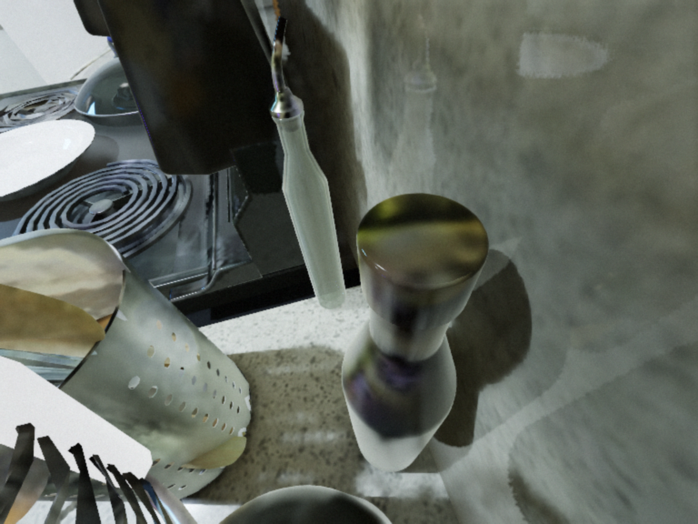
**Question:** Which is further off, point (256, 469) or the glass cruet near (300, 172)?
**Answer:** Point (256, 469)

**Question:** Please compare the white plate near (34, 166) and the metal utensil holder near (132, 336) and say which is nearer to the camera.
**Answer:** The metal utensil holder

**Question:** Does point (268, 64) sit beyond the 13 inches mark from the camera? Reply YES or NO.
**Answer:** NO

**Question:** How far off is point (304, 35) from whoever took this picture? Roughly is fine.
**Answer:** 12 inches

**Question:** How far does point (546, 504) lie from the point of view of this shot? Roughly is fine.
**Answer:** 4 inches

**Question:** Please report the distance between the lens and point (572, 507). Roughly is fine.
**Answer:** 3 inches

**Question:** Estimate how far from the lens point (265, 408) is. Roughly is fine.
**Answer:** 11 inches

